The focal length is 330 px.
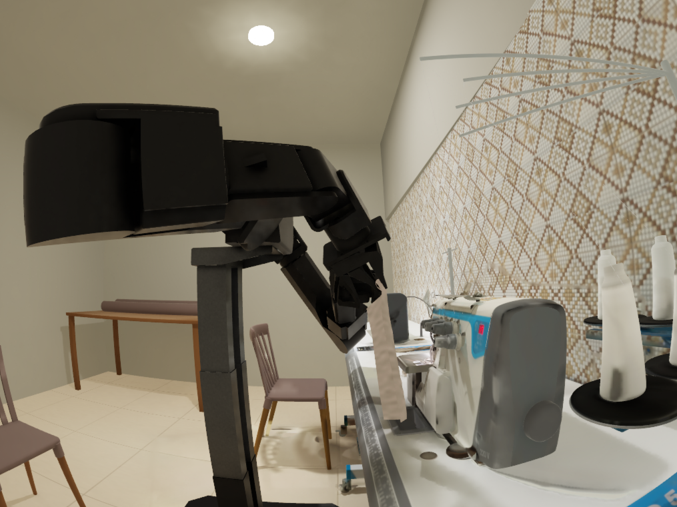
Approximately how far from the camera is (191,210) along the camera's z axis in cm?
25.3

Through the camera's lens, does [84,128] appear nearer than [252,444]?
Yes

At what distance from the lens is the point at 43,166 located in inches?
6.22

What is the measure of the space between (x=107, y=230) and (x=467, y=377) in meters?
0.476

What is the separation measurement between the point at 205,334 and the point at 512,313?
0.606 m

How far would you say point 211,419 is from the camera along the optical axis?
2.111ft

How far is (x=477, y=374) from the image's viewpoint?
0.399 meters

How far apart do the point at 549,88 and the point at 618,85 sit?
12.3cm

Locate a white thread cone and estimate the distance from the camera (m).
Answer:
(627,362), 0.195 m

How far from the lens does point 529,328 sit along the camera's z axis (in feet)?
1.213

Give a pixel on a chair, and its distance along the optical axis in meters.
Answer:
[29,438], 0.687 meters

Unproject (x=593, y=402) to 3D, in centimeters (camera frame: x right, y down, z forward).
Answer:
(23.5, 13.7, 21.4)

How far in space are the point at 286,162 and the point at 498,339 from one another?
0.335 metres

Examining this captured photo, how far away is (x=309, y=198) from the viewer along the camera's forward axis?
351 mm

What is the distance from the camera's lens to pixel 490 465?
34.6 cm

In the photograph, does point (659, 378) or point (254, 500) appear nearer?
point (659, 378)

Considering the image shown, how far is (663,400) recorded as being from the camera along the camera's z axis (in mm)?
162

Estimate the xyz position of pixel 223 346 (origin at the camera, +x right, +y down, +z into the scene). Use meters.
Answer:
(-0.253, 0.205, 0.666)

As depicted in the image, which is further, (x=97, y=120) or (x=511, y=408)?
(x=511, y=408)
